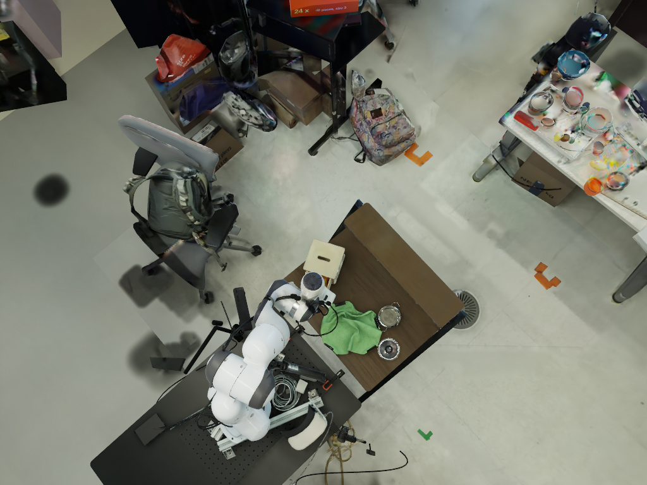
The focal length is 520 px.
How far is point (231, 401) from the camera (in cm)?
154.5
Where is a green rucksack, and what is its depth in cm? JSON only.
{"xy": [177, 200], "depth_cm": 244.1}
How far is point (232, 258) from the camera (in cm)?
318.5
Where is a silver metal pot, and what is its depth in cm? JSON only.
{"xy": [386, 320], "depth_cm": 232.3}
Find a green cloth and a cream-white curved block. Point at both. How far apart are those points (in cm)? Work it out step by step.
Green cloth: at (359, 324), depth ~ 229.3 cm
Cream-white curved block: at (308, 434), depth ~ 203.1 cm
Gap across the image ~ 44.1 cm
Depth gap = 229.3 - 203.1 = 26.2 cm
Total distance = sqrt(gap across the image**2 + depth gap**2) = sqrt(44.1**2 + 26.2**2) = 51.3 cm
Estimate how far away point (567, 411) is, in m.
2.84
